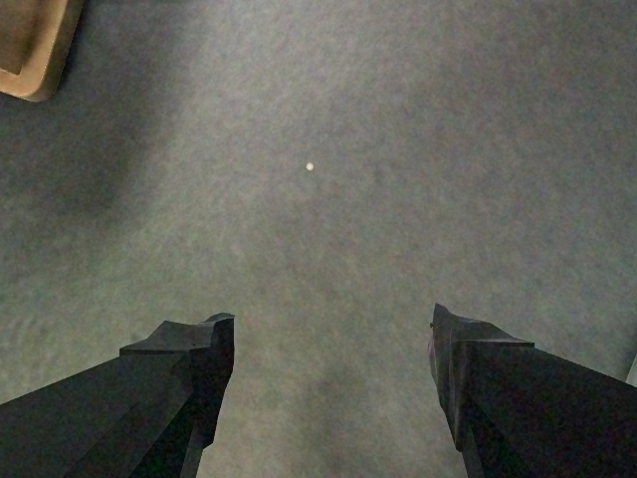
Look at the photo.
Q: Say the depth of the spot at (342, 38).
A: 18.7 centimeters.
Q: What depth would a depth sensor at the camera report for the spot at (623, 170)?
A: 18.4 centimeters.
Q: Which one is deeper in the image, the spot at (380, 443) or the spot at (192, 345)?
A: The spot at (380, 443).
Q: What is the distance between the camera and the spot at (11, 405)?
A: 7.6 centimeters.
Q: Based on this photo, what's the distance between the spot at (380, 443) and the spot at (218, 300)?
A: 7.8 centimeters.
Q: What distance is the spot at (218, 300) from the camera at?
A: 19.6 centimeters.
